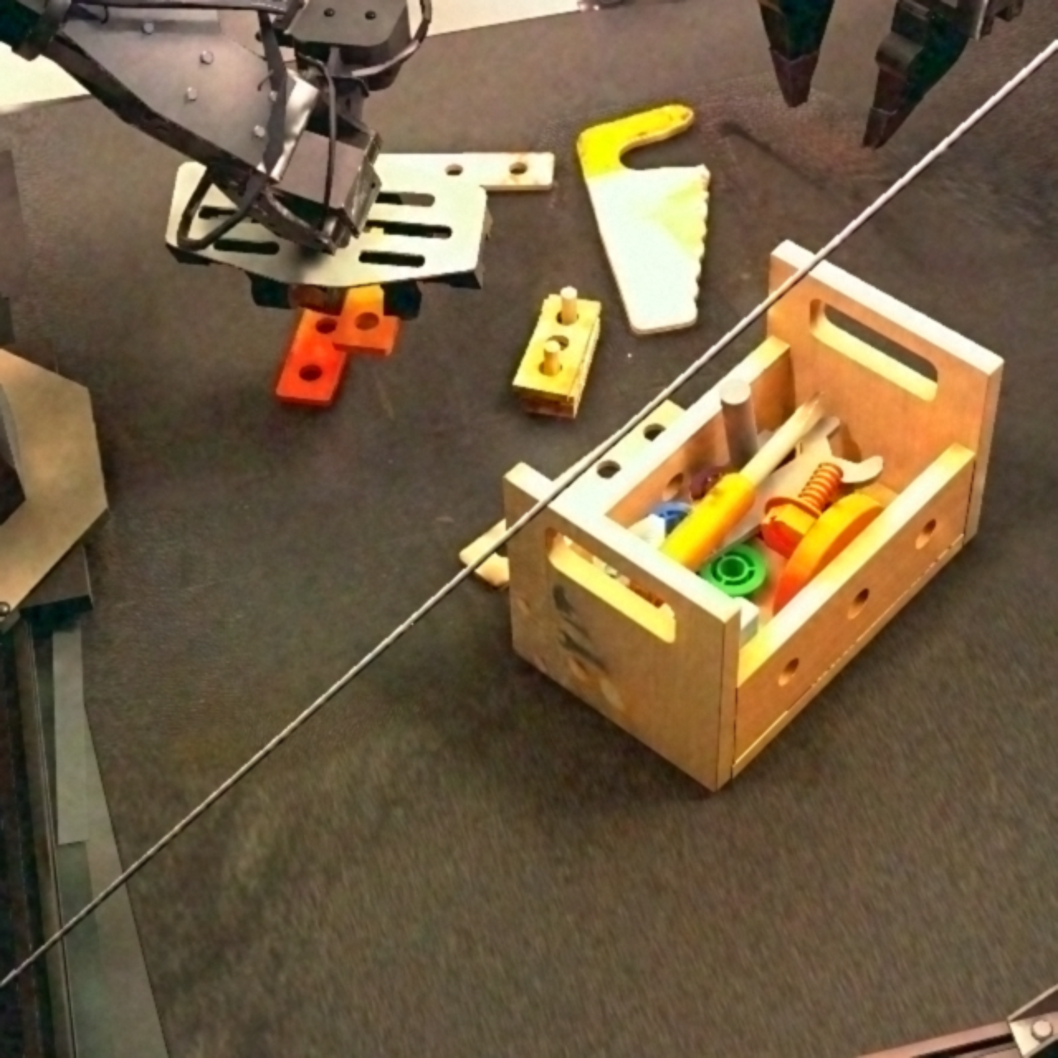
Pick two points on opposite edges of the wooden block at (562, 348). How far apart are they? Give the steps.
Physical size ≈ 3.0 cm
Edge pixels: (532, 338), (583, 356)
Apparent size = sqrt((583 - 532)^2 + (356 - 338)^2) = 54 px
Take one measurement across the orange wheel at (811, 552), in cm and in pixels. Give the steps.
Physical size ≈ 6.1 cm
Edge pixels: (777, 588), (867, 497)
Apparent size = sqrt((867 - 777)^2 + (588 - 497)^2) = 128 px
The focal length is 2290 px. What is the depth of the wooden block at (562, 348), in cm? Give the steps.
Distance from the camera = focal length * physical size / apparent size = 2290 * 3.0 / 54 = 127.2 cm
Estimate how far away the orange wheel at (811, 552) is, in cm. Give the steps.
Distance from the camera = focal length * physical size / apparent size = 2290 * 6.1 / 128 = 109.1 cm
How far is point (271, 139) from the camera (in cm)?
94.5
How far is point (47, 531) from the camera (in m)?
1.135
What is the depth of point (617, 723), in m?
1.078
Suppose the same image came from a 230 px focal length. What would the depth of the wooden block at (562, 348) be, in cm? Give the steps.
Distance from the camera = focal length * physical size / apparent size = 230 * 3.0 / 54 = 12.8 cm
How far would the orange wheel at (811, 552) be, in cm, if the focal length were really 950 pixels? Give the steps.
Distance from the camera = focal length * physical size / apparent size = 950 * 6.1 / 128 = 45.3 cm
